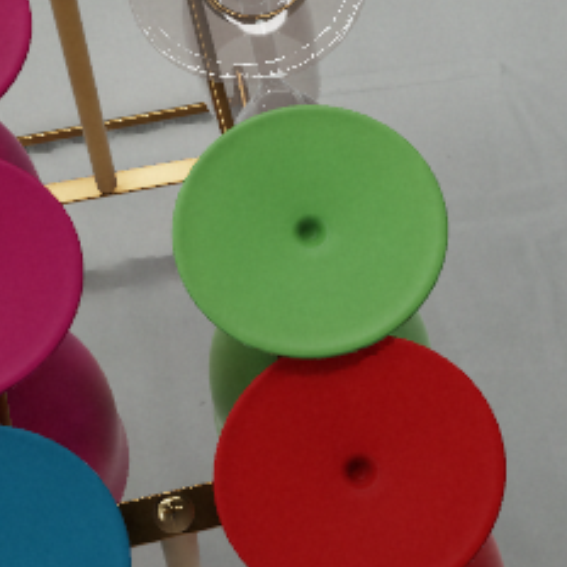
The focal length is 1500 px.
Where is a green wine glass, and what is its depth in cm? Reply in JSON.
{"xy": [349, 273], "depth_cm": 40.9}
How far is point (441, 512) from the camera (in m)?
0.381
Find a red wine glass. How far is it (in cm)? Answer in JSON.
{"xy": [320, 519], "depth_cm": 38.3}
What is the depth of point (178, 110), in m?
0.791
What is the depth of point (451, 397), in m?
0.394
